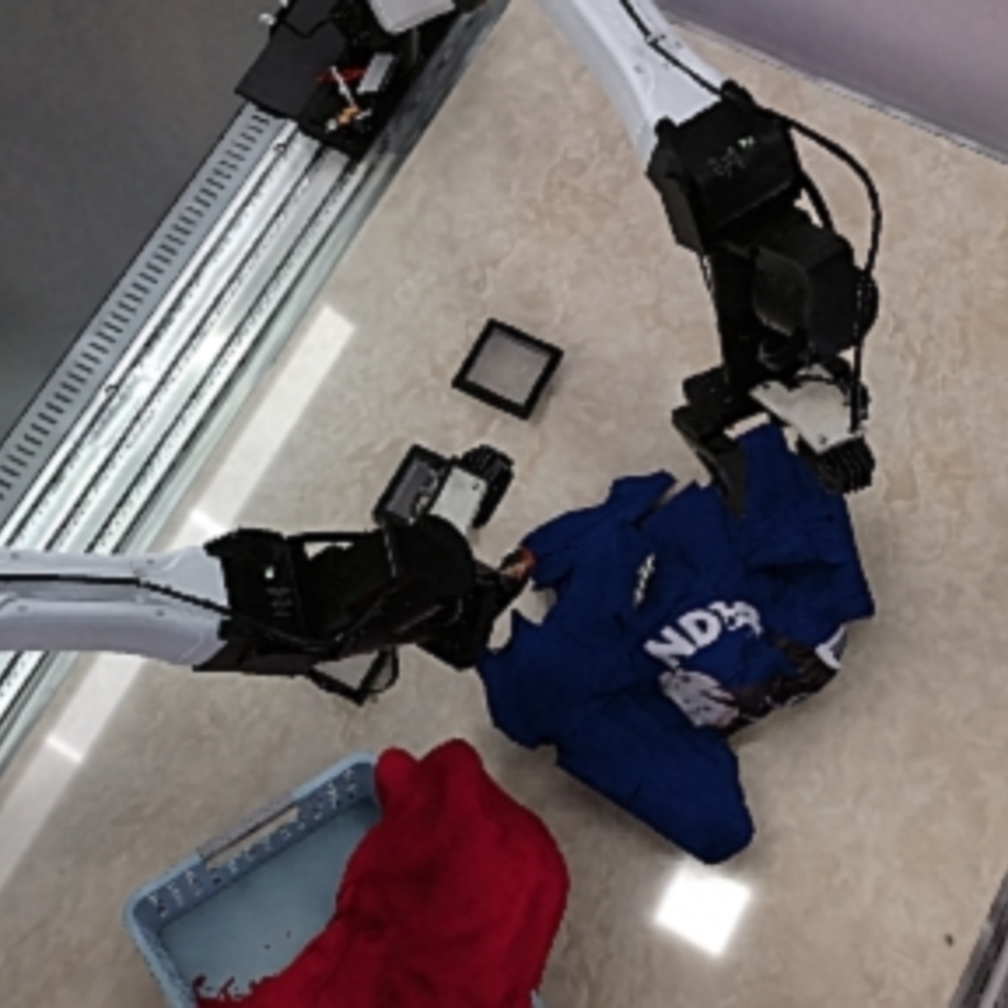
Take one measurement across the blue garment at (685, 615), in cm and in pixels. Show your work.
Actual size: about 25.5 cm
Edges: (531, 532), (822, 689)
Size in pixels = sqrt((822 - 531)^2 + (689 - 532)^2) = 331 px
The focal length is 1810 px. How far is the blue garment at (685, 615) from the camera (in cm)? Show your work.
Depth = focal length * actual size / size in pixels = 1810 * 25.5 / 331 = 139.4 cm
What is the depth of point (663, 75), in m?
1.159
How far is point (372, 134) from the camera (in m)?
1.595
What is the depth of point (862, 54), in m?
1.657
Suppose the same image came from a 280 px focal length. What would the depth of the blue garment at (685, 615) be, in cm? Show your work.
Depth = focal length * actual size / size in pixels = 280 * 25.5 / 331 = 21.6 cm
